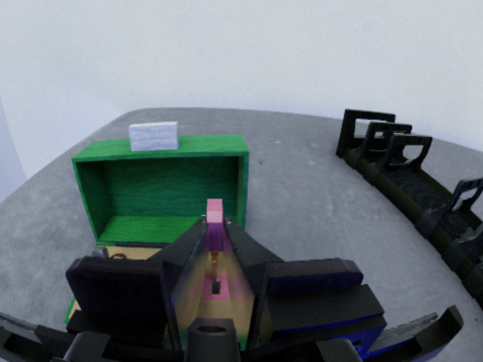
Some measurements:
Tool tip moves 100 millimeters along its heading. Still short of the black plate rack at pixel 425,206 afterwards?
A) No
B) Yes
A) No
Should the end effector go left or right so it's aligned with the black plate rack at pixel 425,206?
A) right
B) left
A) right
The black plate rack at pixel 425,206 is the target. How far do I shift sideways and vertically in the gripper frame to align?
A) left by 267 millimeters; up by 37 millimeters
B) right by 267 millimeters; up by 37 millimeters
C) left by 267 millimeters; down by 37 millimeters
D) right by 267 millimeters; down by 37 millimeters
D) right by 267 millimeters; down by 37 millimeters
